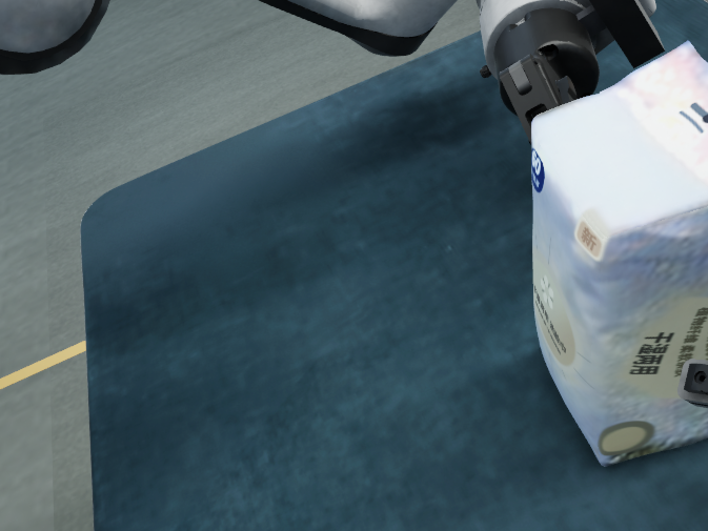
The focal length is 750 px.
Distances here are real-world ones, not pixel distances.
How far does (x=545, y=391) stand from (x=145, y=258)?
437mm

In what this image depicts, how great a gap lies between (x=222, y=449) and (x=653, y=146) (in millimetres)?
383

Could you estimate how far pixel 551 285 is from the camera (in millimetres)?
427

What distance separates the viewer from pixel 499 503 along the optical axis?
1.598 feet

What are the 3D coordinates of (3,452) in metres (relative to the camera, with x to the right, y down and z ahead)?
(-0.786, 0.420, 1.668)

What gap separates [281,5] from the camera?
22.54 inches

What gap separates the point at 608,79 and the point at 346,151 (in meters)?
0.277

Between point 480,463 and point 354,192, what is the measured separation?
0.328 metres

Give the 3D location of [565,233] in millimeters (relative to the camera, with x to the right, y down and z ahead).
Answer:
(110, -16, 388)

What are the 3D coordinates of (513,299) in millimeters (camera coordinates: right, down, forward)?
(129, 27, 600)

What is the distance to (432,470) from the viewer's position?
516 millimetres

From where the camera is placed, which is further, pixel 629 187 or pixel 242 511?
pixel 242 511

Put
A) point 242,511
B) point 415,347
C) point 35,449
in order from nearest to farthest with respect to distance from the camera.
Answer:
point 242,511 < point 415,347 < point 35,449

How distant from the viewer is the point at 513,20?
0.581m

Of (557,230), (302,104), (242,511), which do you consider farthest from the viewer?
(302,104)

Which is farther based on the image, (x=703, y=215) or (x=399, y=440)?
(x=399, y=440)

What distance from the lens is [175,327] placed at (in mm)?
688

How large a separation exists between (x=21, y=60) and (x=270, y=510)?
0.342 meters

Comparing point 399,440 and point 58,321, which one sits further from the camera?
point 58,321

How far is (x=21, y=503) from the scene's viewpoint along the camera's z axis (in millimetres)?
1556

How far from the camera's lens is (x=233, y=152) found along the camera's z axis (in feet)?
2.821

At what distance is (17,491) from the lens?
5.185 feet

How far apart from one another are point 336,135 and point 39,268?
1559mm
